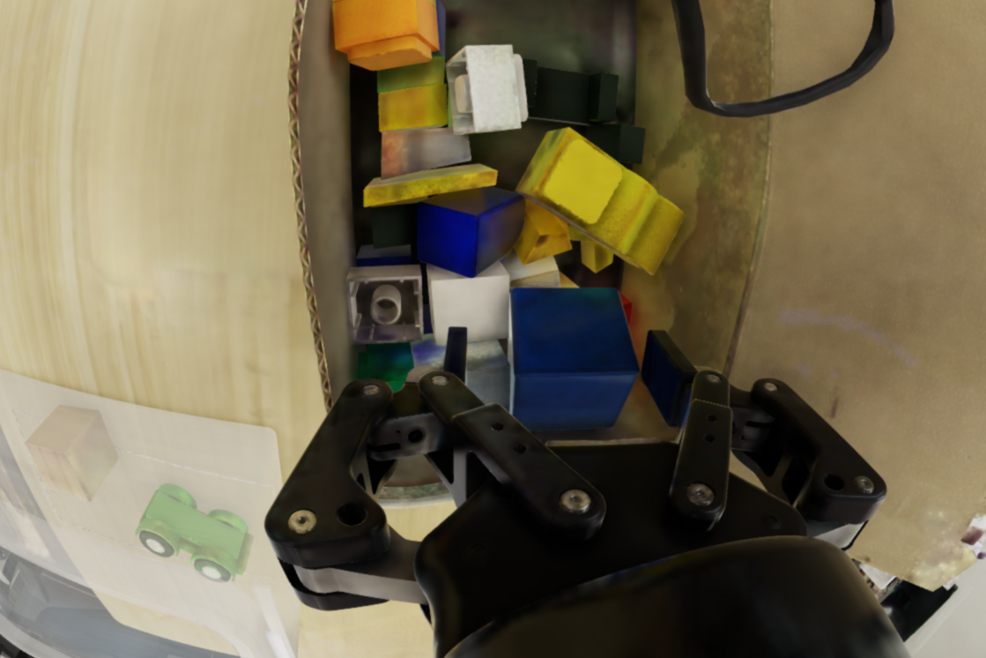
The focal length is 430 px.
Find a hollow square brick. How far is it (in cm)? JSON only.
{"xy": [389, 298], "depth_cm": 18.2}
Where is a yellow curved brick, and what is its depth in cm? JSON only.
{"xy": [561, 174], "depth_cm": 16.1}
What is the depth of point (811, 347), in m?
0.131
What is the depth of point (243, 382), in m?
0.240
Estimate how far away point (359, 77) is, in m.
0.190
